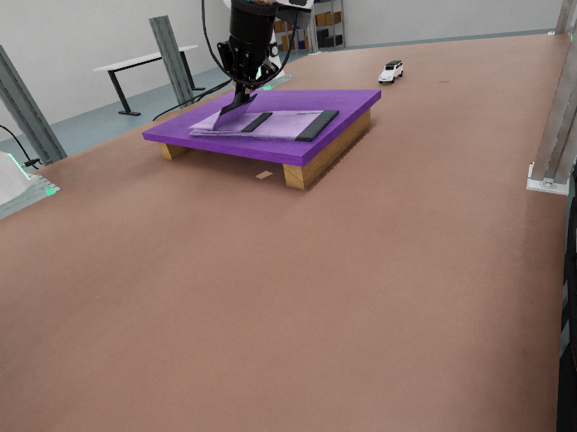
> Measured from the camera, is the cloth at 281,128 farther than the surface at 466,280?
Yep.
> hey which is further back, the surface at 543,159 or the surface at 506,385
surface at 543,159
> What is the distance between the camera and the surface at 548,154? Answer in mm.
433
> farther from camera: the surface at 189,297 than the surface at 444,194?
Nope.
> Work out how far the cloth at 281,128 is from the surface at 193,293. Answer in mm.
340
> How far is the surface at 193,293 from me, looking through this camera? Answer in mm.
392
> what is distance between the surface at 466,280 and the surface at 543,159
Answer in mm.
244
> How far apart, point to point, are the surface at 506,385 and the surface at 189,297? Answer in mm.
329
